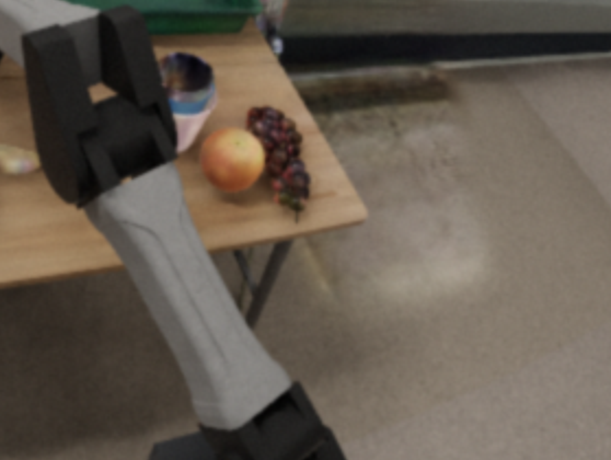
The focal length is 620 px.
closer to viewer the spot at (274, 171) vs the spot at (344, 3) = The spot at (274, 171)
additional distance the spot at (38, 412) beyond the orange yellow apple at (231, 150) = 23.1 cm
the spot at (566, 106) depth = 209.3 cm
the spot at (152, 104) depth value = 44.3 cm
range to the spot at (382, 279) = 135.7 cm
